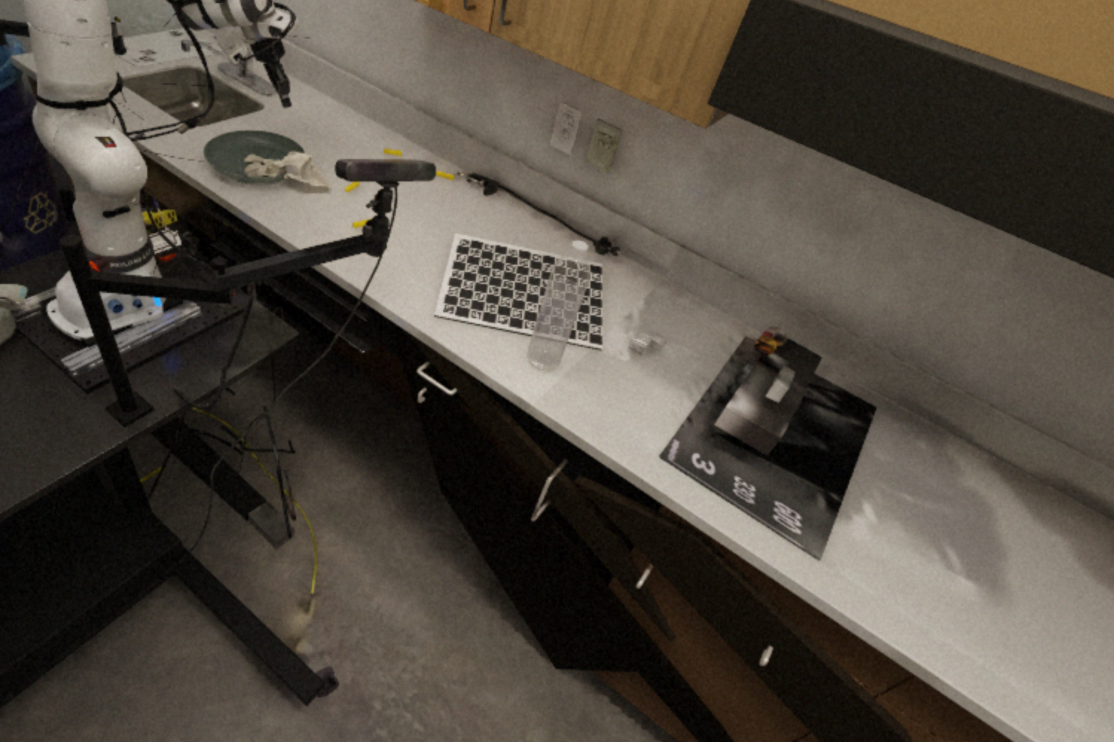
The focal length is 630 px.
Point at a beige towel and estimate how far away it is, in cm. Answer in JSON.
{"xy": [305, 174], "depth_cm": 159.3}
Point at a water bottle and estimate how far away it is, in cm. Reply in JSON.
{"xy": [567, 299], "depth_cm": 115.3}
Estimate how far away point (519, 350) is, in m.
1.328
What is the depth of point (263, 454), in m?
2.052
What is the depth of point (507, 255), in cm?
152.2
